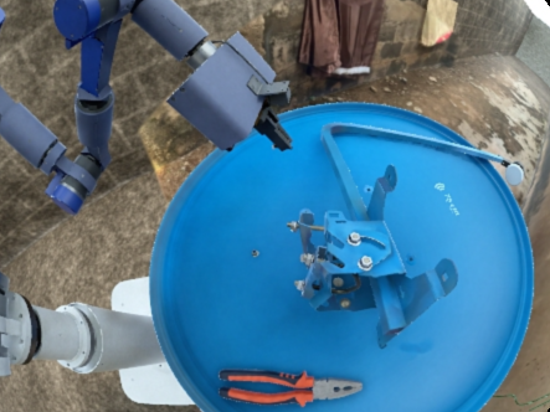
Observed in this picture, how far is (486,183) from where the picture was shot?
40.0 cm

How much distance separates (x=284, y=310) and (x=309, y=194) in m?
0.19

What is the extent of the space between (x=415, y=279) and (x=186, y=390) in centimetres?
31.3

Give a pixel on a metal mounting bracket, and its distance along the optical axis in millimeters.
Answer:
(384,272), 179 millimeters

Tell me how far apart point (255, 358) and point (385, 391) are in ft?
0.60

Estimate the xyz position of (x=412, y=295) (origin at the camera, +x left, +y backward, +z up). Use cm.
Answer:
(-11.3, -16.4, -7.3)

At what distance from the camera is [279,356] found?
10.61 inches

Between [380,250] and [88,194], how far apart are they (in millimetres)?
498

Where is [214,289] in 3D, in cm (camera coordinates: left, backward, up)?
(8.8, -32.9, -12.3)

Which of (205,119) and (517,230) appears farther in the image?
(517,230)

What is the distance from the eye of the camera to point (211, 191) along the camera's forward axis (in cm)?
43.9

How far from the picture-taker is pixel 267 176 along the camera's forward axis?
42.9 centimetres

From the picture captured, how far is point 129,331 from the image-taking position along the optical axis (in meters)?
0.45

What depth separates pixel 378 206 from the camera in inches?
9.34

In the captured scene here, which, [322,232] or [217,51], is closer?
[217,51]

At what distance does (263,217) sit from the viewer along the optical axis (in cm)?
38.1

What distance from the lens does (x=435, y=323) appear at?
263 mm

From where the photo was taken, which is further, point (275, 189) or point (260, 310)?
point (275, 189)
